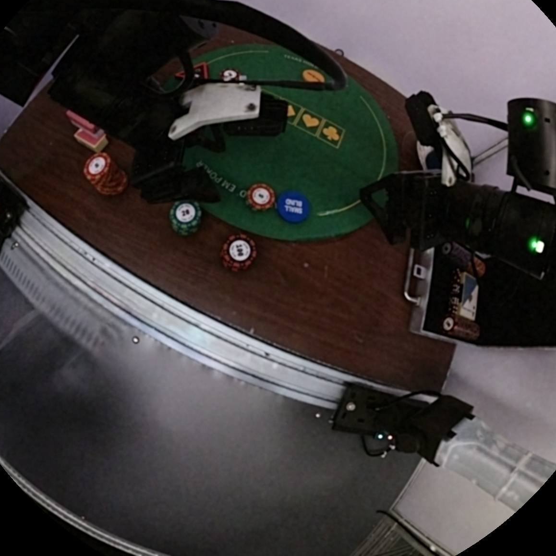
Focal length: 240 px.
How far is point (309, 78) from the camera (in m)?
0.43
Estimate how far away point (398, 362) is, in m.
0.35
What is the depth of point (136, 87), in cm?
11.9
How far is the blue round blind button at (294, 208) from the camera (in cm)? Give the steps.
True span ≈ 4.9 cm
Endpoints: (280, 195), (304, 218)
Span in the image = √((304 − 280)² + (218 − 195)²) = 33 px
Depth = focal length × true span ÷ span in the image = 240 × 4.9 ÷ 33 = 35.6 cm
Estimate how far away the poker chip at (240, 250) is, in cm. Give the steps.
True span ≈ 4.0 cm
Endpoints: (223, 250), (256, 250)
Span in the image = 256 − 223 = 33 px
Depth = focal length × true span ÷ span in the image = 240 × 4.0 ÷ 33 = 29.1 cm
